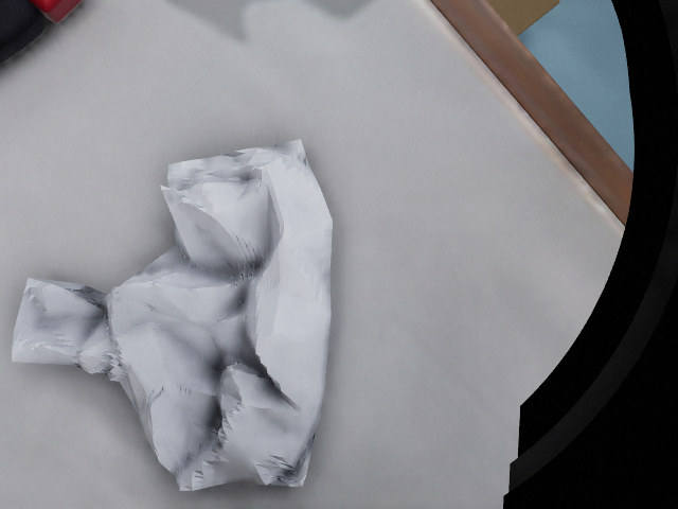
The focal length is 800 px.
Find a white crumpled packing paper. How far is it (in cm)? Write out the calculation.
Position in the image: (250, 392)
Edge pixels: (19, 310), (330, 316)
Size in the image = sqrt((330 - 19)^2 + (316 - 310)^2) = 311 px
Actual size: about 10.0 cm
Depth = focal length * actual size / size in the image = 800 * 10.0 / 311 = 25.7 cm
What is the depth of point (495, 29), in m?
0.282
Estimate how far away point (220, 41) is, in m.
0.279
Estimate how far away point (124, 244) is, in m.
0.280
